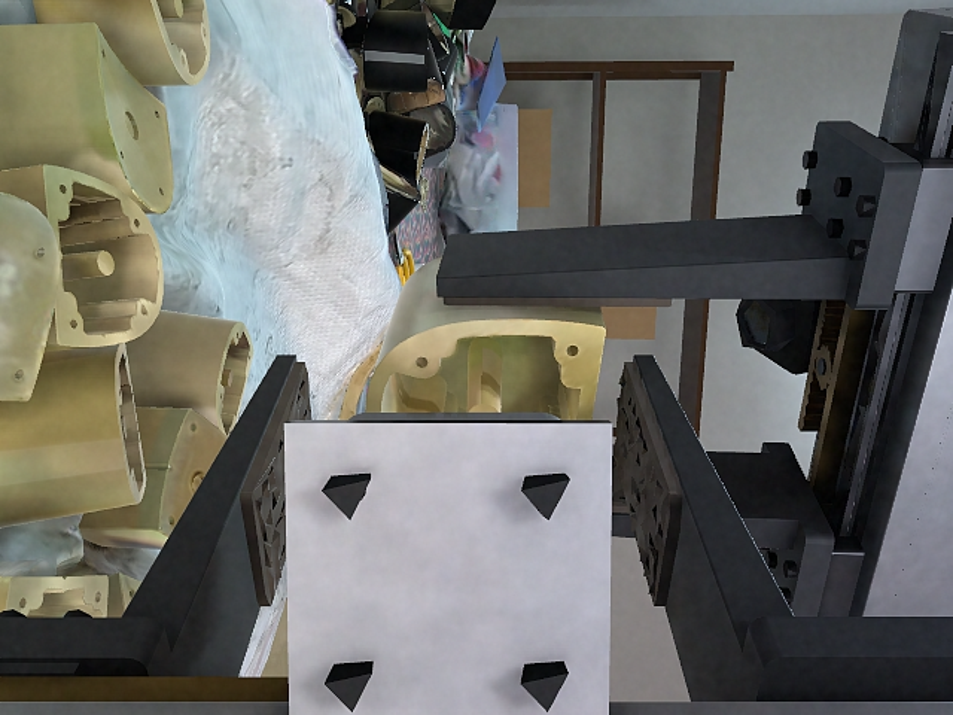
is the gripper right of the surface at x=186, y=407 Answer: Yep.
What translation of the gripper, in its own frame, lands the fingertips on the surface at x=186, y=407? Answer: The hand-frame displacement from the fingertips to the surface at x=186, y=407 is 107 millimeters to the left, 68 millimeters down and 110 millimeters forward.
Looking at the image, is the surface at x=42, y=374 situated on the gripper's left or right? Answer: I'm going with left.
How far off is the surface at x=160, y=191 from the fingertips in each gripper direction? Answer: Move 99 millimeters to the left, 17 millimeters up and 104 millimeters forward.
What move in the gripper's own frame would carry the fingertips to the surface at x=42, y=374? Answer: In the gripper's frame, the offset from the fingertips to the surface at x=42, y=374 is 116 millimeters to the left, 16 millimeters down and 43 millimeters forward.
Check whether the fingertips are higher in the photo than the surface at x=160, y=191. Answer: Nope.
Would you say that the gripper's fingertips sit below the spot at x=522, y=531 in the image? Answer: Nope.
